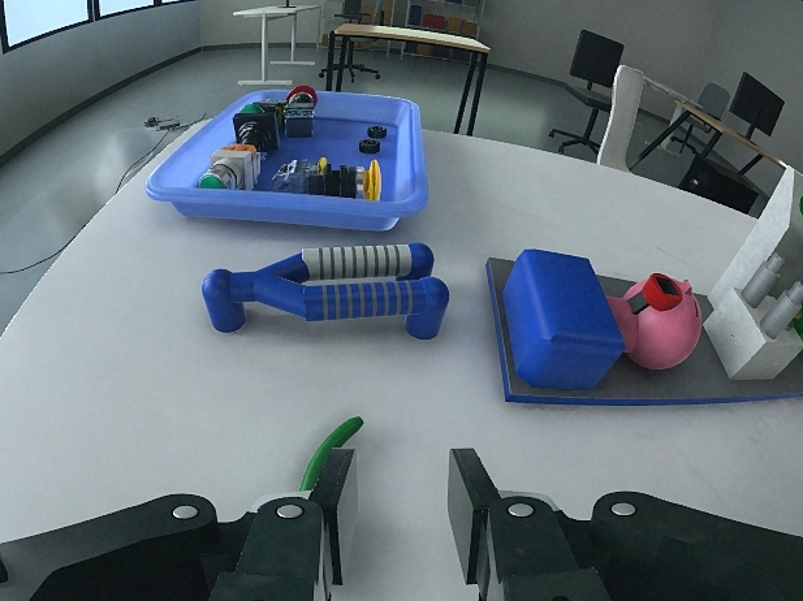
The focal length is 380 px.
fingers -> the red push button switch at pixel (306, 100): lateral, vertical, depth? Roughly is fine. 0.11 meters left, 0.29 meters up, 0.28 meters forward
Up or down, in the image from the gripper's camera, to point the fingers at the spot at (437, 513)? down
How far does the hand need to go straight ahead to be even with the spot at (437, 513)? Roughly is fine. approx. 0.04 meters
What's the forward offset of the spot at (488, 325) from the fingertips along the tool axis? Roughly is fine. approx. 0.12 meters
